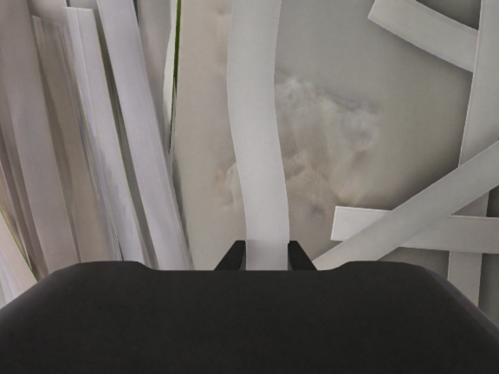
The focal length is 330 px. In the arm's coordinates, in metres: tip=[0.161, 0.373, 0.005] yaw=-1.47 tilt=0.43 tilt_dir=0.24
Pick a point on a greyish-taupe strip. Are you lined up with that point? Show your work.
Greyish-taupe strip: pixel (13, 49)
Spot straight below the gripper: (272, 221)
Gap right in the image ≈ -0.139 m
Gap up in the image ≈ 0.095 m
Image right, in the arm's axes = (cos(yaw), sin(yaw)) = (cos(-1.47), sin(-1.47)) = (0.101, -0.995)
Image up, in the arm's axes = (-sin(yaw), cos(yaw)) = (0.995, 0.101)
Move = gap right × image right + gap up × image up = -0.139 × (0.101, -0.995) + 0.095 × (0.995, 0.101) = (0.080, 0.148) m
Goal = tip + move = (0.161, 0.373) + (0.080, 0.148) = (0.241, 0.521) m
Distance to move = √(0.080² + 0.148²) = 0.168 m
Lined up (within 0.02 m)? 0.168 ≥ 0.02, so no
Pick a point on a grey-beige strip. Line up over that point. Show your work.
Grey-beige strip: pixel (50, 49)
Spot straight below the gripper: (272, 221)
Gap right in the image ≈ -0.120 m
Gap up in the image ≈ 0.096 m
Image right, in the arm's axes = (cos(yaw), sin(yaw)) = (cos(-1.47), sin(-1.47)) = (0.101, -0.995)
Image up, in the arm's axes = (-sin(yaw), cos(yaw)) = (0.995, 0.101)
Move = gap right × image right + gap up × image up = -0.120 × (0.101, -0.995) + 0.096 × (0.995, 0.101) = (0.083, 0.129) m
Goal = tip + move = (0.161, 0.373) + (0.083, 0.129) = (0.244, 0.502) m
Distance to move = √(0.083² + 0.129²) = 0.153 m
Lined up before moving (within 0.02 m)? 0.153 ≥ 0.02, so no
